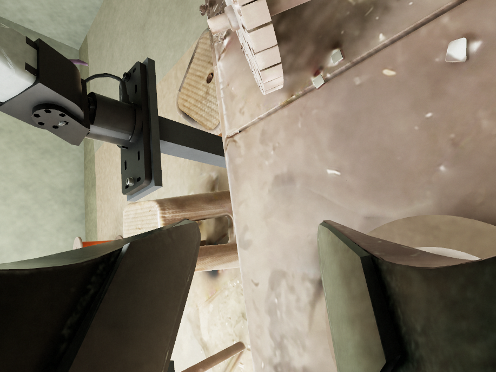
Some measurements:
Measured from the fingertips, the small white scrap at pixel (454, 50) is 173 millimetres away.
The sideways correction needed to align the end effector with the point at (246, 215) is 20 millimetres to the left.
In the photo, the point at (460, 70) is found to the right of the gripper.
